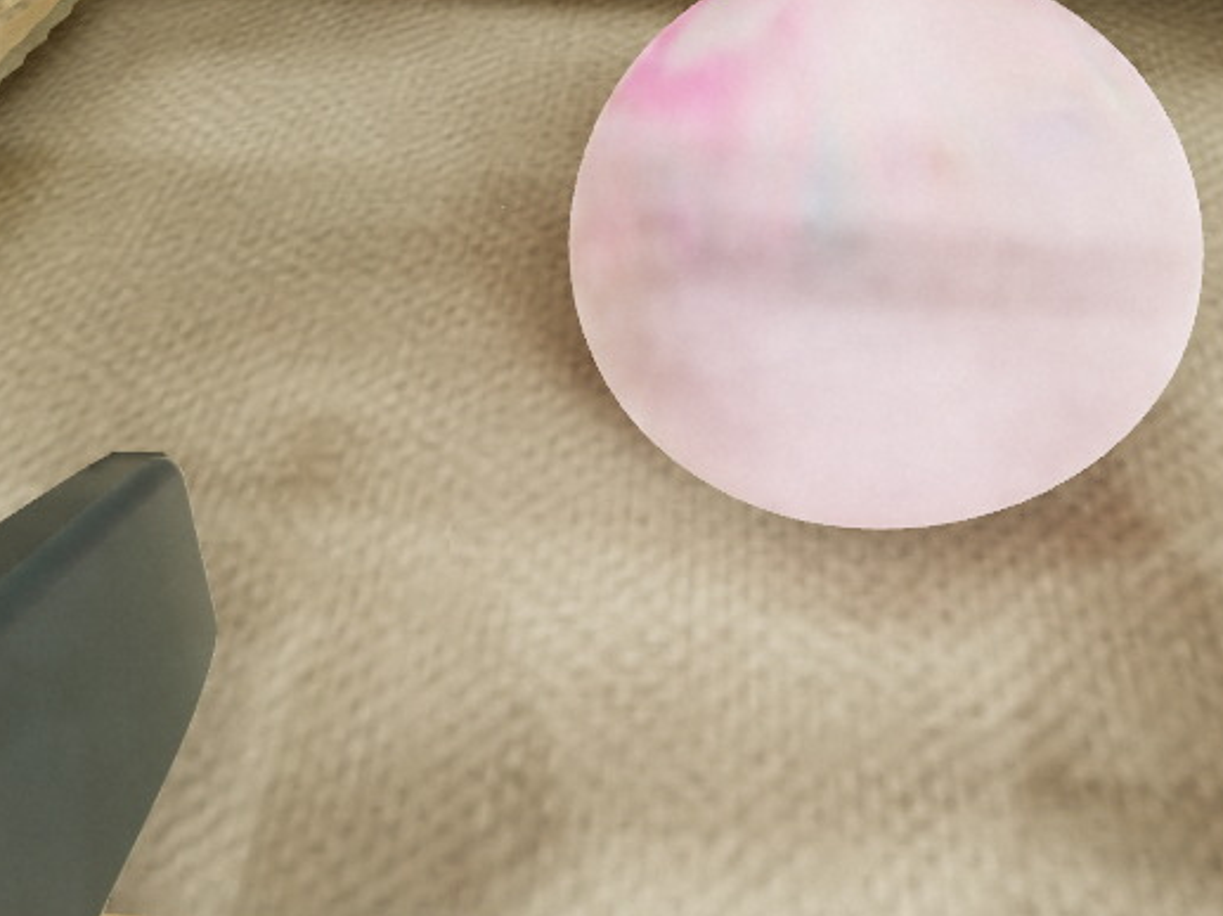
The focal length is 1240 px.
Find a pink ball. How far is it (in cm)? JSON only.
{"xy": [930, 202], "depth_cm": 10.7}
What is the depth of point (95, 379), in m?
0.154
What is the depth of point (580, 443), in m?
0.145
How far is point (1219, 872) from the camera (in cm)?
10.9
